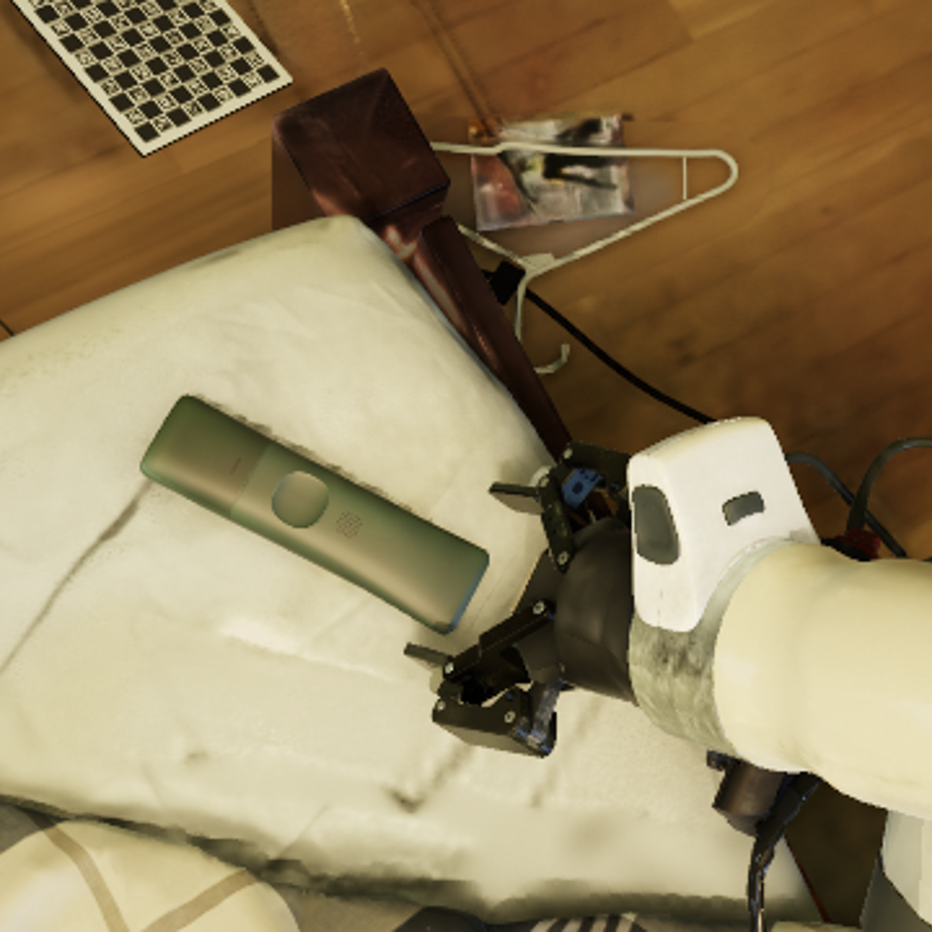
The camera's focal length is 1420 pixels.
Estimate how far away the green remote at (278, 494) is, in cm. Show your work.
Physical span ≈ 18.5 cm
Edges: (158, 431), (473, 597)
Apparent span = √((473 - 158)² + (597 - 431)²) = 356 px
Depth = focal length × physical span / apparent span = 1420 × 18.5 / 356 = 73.8 cm
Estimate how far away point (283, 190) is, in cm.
101.4
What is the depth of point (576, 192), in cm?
149.4
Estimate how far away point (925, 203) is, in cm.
155.3
